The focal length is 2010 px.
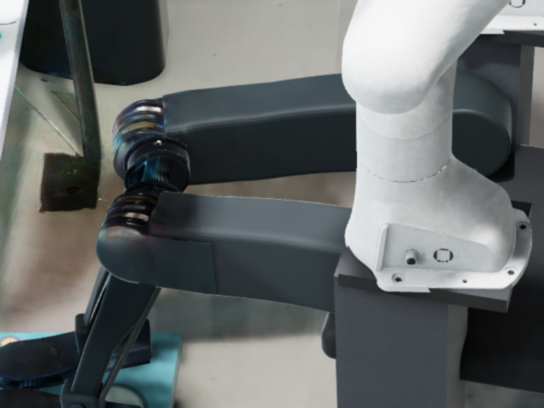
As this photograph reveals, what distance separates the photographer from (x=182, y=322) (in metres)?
3.29

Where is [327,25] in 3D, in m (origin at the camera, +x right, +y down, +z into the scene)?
(0.106, -0.342, 3.844)

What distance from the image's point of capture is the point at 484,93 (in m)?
2.78

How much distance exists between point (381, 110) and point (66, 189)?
1.47 m

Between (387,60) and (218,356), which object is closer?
(387,60)

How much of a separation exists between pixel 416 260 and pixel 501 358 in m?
0.30

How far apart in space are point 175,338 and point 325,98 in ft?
1.93

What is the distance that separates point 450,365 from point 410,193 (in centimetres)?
29.1

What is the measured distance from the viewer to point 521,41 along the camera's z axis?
8.929 ft

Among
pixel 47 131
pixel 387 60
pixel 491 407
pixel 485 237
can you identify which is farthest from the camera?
pixel 47 131

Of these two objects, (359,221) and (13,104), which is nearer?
(359,221)

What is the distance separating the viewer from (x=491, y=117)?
9.024ft

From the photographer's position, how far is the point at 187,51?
3.80 metres

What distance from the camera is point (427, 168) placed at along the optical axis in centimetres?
229.9

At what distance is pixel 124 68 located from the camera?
3705 mm

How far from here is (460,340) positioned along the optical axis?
2.57 meters

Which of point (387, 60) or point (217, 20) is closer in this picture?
point (387, 60)

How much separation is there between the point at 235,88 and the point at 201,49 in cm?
97.7

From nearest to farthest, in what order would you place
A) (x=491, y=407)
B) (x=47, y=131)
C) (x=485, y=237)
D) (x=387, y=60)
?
(x=387, y=60) < (x=485, y=237) < (x=491, y=407) < (x=47, y=131)

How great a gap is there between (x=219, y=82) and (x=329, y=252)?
1198 millimetres

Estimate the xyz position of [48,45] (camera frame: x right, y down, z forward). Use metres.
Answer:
(-0.412, -0.293, 3.714)

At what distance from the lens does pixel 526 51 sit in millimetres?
2823

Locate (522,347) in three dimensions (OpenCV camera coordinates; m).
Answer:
(0.324, 0.185, 2.604)
